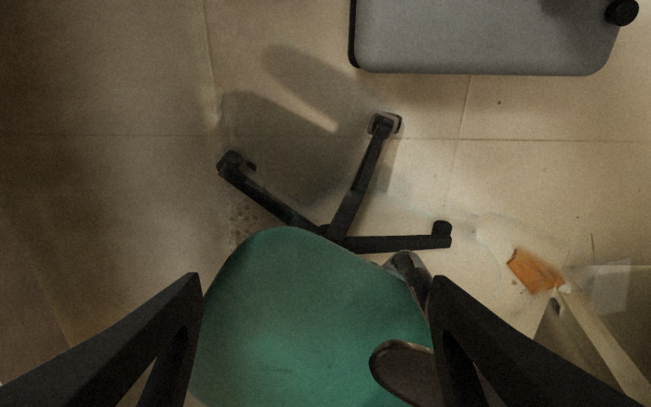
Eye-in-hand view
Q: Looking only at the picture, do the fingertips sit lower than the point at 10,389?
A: No.
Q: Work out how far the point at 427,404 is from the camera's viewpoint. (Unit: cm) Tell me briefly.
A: Somewhere near 41.2 centimetres.
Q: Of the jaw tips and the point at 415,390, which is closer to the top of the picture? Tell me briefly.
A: The jaw tips are closer to the top edge than the point at 415,390.
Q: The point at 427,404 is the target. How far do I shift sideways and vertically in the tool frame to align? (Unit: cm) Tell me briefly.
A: Go 11.0 centimetres to the right and 31.1 centimetres down.
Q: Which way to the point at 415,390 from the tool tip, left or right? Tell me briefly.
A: Going by the photo, right.
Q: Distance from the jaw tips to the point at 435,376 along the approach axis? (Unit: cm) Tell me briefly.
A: Approx. 16.1 centimetres.
